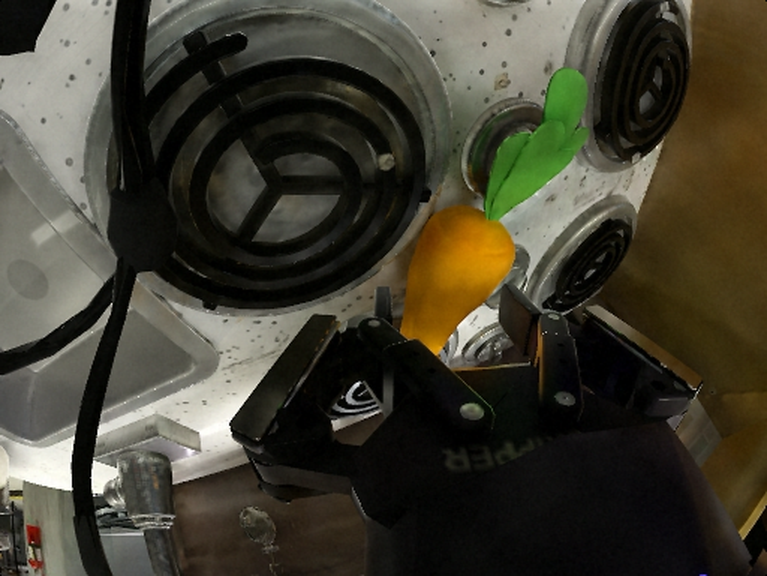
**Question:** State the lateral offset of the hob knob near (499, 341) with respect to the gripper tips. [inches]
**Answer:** 3 inches to the right

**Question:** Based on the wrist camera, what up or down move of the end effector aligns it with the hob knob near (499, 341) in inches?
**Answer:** 3 inches down

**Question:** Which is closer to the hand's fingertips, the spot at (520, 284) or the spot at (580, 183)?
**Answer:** the spot at (520, 284)

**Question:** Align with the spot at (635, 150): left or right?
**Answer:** right

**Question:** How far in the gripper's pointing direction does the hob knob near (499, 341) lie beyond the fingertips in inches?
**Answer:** 3 inches

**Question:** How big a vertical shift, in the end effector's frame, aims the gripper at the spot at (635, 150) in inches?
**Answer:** 4 inches up

